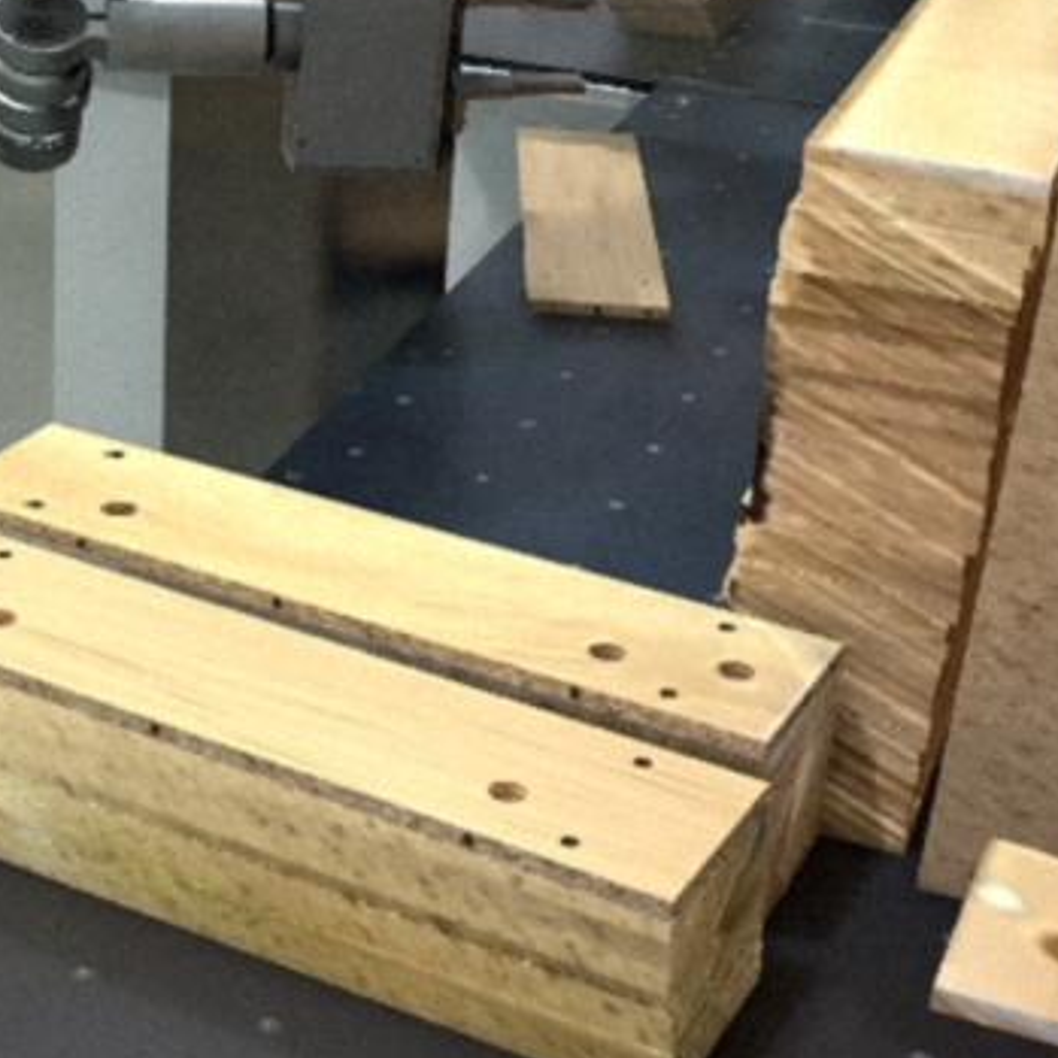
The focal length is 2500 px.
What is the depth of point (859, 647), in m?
1.022
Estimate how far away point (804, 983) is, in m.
0.960
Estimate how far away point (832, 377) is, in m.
0.985
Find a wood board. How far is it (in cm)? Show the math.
Location: (592, 192)
Edge pixels: (521, 228), (651, 221)
Apparent size = sqrt((651 - 521)^2 + (228 - 221)^2) = 130 px
True size ≈ 9.6 cm
Depth = focal length * true size / apparent size = 2500 * 9.6 / 130 = 184.6 cm
